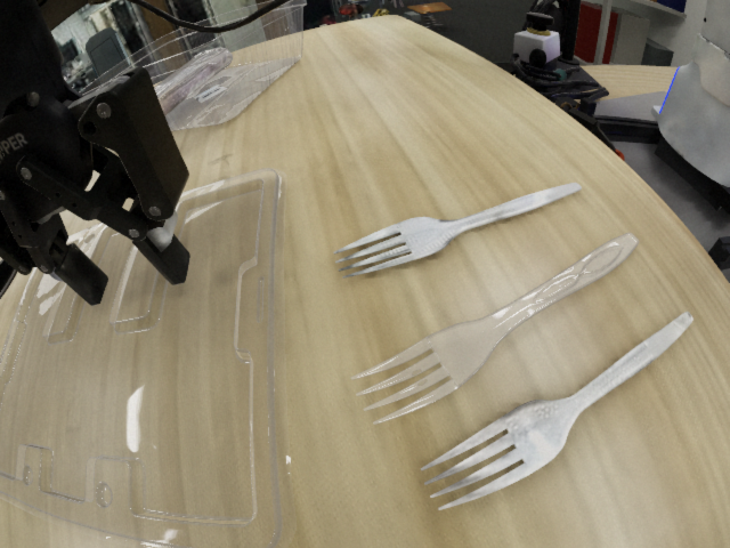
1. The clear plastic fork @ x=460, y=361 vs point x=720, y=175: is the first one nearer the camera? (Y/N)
Y
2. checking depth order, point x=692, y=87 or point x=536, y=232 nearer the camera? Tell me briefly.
Looking at point x=692, y=87 and point x=536, y=232, the camera sits closer to point x=536, y=232.
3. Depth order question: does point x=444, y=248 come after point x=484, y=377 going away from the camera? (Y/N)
Y
